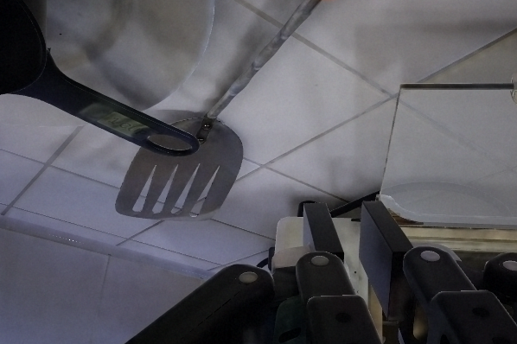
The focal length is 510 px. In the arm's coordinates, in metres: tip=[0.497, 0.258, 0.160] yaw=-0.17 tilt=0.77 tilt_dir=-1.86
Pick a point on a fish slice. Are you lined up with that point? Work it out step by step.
Fish slice: at (211, 150)
Spot straight below the gripper: (346, 13)
Gap right in the picture: about -0.066 m
Gap up in the picture: about -0.109 m
Picture right, in the arm's axes = (cos(yaw), sin(yaw)) = (cos(-0.17), sin(-0.17)) = (0.986, -0.169)
Picture up, in the arm's axes = (-sin(yaw), cos(yaw)) = (0.169, 0.986)
Move = gap right * picture right + gap up * picture up = -0.066 * (0.986, -0.169) + (-0.109) * (0.169, 0.986) = (-0.083, -0.096) m
New position = tip + move = (0.497, 0.258) + (-0.083, -0.096) = (0.414, 0.162) m
Length of the move = sqrt((-0.083)^2 + (-0.096)^2) = 0.127 m
Lined up (within 0.02 m)? 0.127 >= 0.02, so no
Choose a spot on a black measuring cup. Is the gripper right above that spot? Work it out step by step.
Black measuring cup: at (47, 80)
Spot straight below the gripper: (346, 13)
Gap right in the picture: about -0.112 m
Gap up in the picture: about 0.003 m
Picture right, in the arm's axes = (cos(yaw), sin(yaw)) = (cos(-0.17), sin(-0.17)) = (0.986, -0.169)
Picture up, in the arm's axes = (-sin(yaw), cos(yaw)) = (0.169, 0.986)
Move = gap right * picture right + gap up * picture up = -0.112 * (0.986, -0.169) + 0.003 * (0.169, 0.986) = (-0.110, 0.022) m
New position = tip + move = (0.497, 0.258) + (-0.110, 0.022) = (0.387, 0.280) m
Length of the move = sqrt((-0.110)^2 + 0.022^2) = 0.112 m
Lined up (within 0.02 m)? 0.112 >= 0.02, so no
